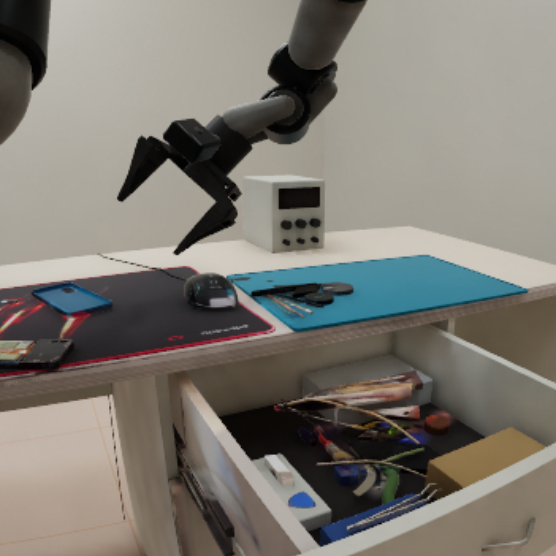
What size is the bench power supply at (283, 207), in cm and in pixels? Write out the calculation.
True span ~ 16.6 cm
Edges: (283, 176), (283, 251)
Apparent span = 251 - 176 = 75 px
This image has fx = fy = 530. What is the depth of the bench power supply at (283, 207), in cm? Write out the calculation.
Distance from the camera = focal length * true span / apparent span = 530 * 16.6 / 75 = 117.3 cm
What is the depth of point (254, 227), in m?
1.213
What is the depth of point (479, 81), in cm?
174.7
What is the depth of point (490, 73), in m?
1.694
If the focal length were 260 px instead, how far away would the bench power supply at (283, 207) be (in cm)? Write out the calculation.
Distance from the camera = focal length * true span / apparent span = 260 * 16.6 / 75 = 57.5 cm
